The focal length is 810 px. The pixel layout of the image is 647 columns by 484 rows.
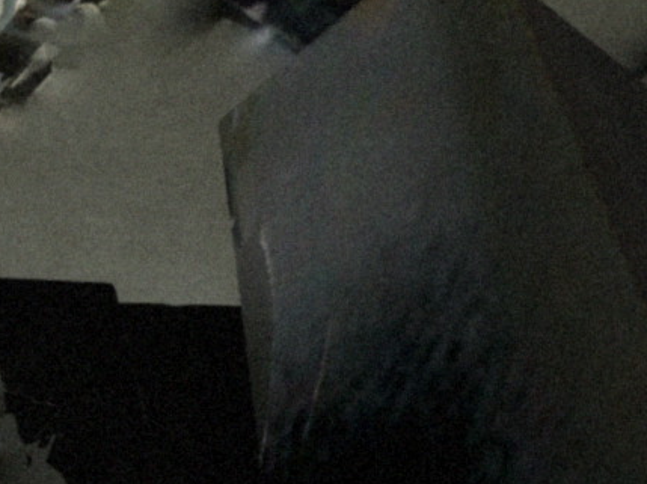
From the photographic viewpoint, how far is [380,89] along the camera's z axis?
31.3 cm

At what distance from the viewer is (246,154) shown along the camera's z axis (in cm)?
36.0

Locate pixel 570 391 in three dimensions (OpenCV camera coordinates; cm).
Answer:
(6.9, 4.2, 23.3)

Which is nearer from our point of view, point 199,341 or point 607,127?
point 607,127

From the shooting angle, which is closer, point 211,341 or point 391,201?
point 391,201

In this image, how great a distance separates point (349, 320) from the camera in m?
0.295

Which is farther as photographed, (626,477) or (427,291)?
(427,291)

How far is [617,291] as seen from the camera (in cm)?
23.1

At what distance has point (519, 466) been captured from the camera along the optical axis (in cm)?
23.8

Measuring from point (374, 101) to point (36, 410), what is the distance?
17.8 cm

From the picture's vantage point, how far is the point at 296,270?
0.320 meters

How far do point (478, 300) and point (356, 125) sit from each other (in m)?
0.092

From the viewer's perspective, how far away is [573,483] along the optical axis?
226mm

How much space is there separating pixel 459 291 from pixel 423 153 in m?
0.054

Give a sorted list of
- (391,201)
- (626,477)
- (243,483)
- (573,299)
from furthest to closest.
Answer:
1. (243,483)
2. (391,201)
3. (573,299)
4. (626,477)

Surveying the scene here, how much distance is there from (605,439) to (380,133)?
0.447ft

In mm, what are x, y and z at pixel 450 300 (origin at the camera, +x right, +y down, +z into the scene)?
(41, 19, 268)

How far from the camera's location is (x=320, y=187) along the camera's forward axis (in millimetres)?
322

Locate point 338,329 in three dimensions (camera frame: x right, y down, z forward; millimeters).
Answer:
(5, 32, 298)

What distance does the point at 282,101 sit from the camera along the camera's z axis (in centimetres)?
35.2

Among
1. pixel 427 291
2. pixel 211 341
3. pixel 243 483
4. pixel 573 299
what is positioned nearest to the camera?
pixel 573 299

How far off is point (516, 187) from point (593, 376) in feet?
0.209

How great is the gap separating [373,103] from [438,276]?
0.079 meters
